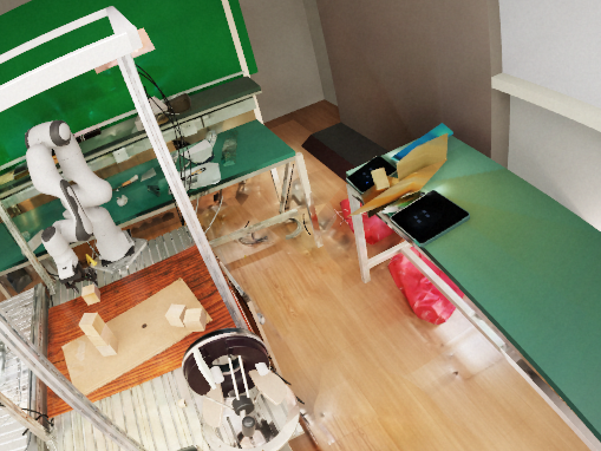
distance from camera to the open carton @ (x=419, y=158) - 194 cm
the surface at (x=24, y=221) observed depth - 240 cm
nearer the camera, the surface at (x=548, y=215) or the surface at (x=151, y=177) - the surface at (x=548, y=215)
